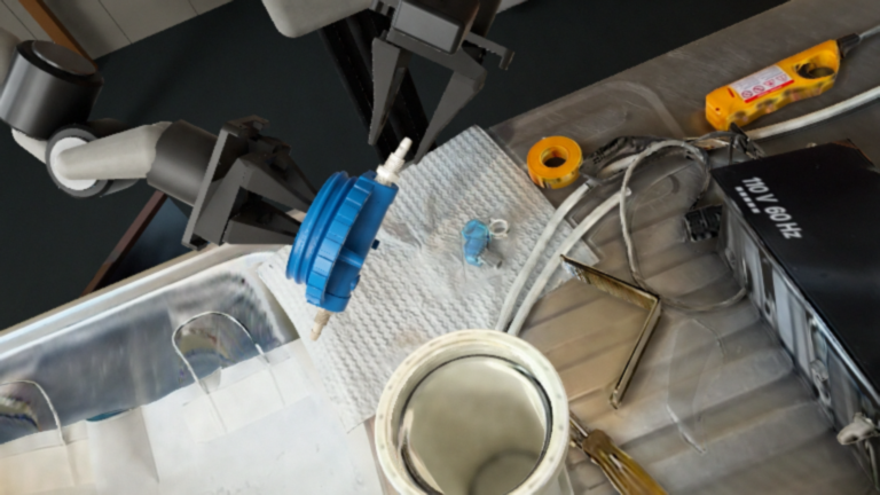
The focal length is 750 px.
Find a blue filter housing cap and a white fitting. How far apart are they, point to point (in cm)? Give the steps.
Blue filter housing cap: pixel (325, 268), depth ≈ 52.9 cm
White fitting: pixel (395, 160), depth ≈ 55.6 cm
Gap in the image plane ≈ 9.2 cm
Depth gap = 55.6 - 52.9 = 2.7 cm
Straight-line distance = sqrt(gap in the image plane^2 + depth gap^2) = sqrt(9.2^2 + 2.7^2) = 9.6 cm
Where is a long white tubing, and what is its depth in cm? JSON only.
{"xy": [562, 210], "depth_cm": 69.3}
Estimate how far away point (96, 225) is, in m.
2.167
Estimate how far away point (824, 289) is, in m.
0.507
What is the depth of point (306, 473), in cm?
80.8
